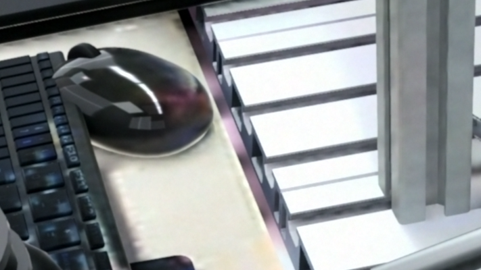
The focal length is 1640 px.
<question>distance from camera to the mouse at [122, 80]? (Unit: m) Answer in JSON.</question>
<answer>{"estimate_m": 0.692}</answer>
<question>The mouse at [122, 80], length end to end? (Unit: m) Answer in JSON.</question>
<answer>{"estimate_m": 0.068}</answer>
